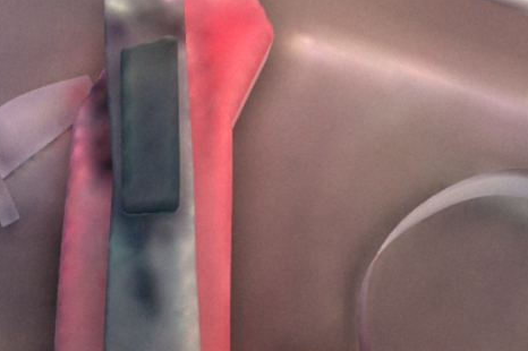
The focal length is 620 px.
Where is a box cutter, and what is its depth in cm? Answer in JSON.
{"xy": [177, 318], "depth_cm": 10.5}
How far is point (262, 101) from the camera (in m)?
0.139
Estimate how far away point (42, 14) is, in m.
0.145
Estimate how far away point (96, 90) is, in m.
0.122
